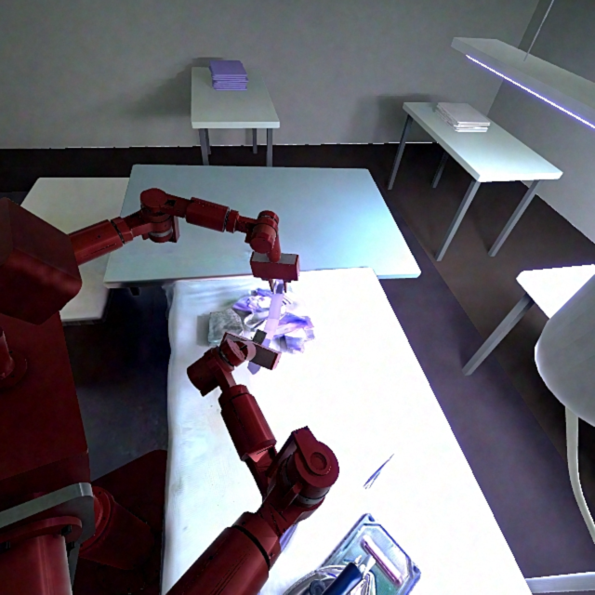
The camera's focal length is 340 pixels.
Find which of point (95, 495) and point (567, 578) lies farther from the camera.
A) point (567, 578)
B) point (95, 495)
B
Say the depth of point (199, 333).
A) 20.1 inches
B) 29.8 inches
C) 44.3 inches
D) 65.7 inches
C
How far is point (216, 321) from where the picture was taken?
A) 22.5 inches
B) 11.4 inches
C) 5.7 inches
D) 44.4 inches
D
what is distance of point (105, 481) to the camera
A) 73.2 inches
B) 50.8 inches
B
How far away from the viewer does point (221, 432) sit?
A) 18.9 inches
B) 36.1 inches
C) 9.9 inches
B
How much distance separates the camera from point (19, 373)?
A) 16.7 inches
B) 7.8 inches
C) 3.6 inches
D) 35.9 inches
A
